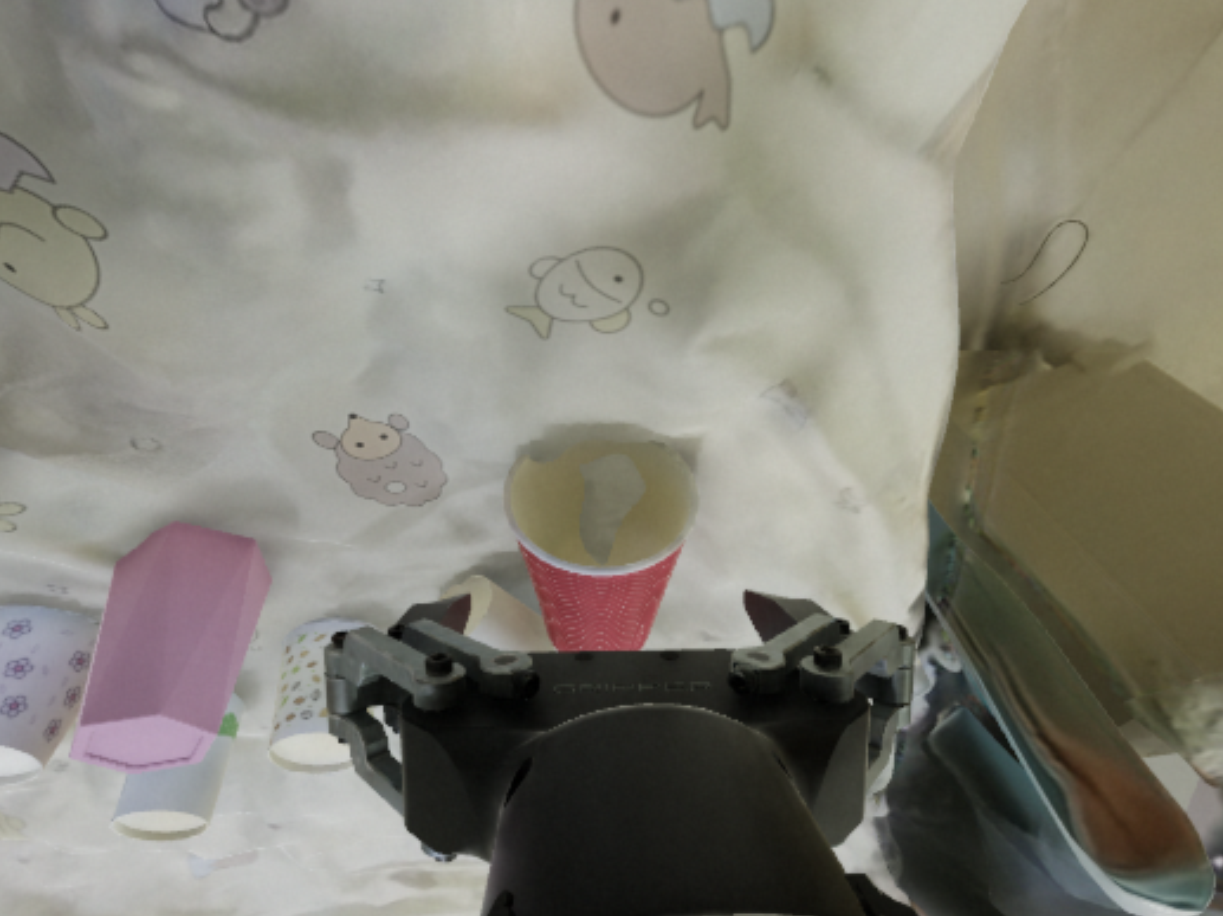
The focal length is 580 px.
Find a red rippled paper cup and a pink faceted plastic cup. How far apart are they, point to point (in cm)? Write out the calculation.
Red rippled paper cup: pixel (656, 531), depth ≈ 31.8 cm
Pink faceted plastic cup: pixel (164, 640), depth ≈ 24.8 cm
Difference across the image ≈ 22.4 cm
Depth difference = 31.8 - 24.8 = 7.0 cm
Distance = sqrt(difference across the image^2 + depth difference^2) = sqrt(22.4^2 + 7.0^2) = 23.5 cm
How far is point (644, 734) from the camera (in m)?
0.08
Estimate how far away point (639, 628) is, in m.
0.30
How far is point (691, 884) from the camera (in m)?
0.05
